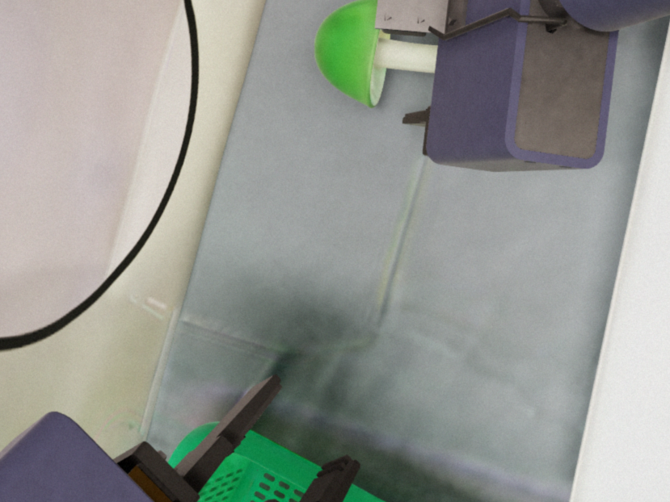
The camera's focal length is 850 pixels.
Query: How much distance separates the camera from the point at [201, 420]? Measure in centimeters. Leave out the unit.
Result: 60.6
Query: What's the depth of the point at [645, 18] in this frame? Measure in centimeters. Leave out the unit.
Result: 30.4
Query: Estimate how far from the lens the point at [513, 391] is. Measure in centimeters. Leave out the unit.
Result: 58.6
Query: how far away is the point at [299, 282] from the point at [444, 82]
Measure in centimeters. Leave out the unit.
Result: 23.1
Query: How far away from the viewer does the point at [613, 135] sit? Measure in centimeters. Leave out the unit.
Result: 57.4
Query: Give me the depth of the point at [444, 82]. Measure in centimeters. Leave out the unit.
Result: 40.5
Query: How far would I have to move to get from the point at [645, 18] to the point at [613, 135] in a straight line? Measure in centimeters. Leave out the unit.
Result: 28.1
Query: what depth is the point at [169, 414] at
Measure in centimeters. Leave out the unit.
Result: 60.9
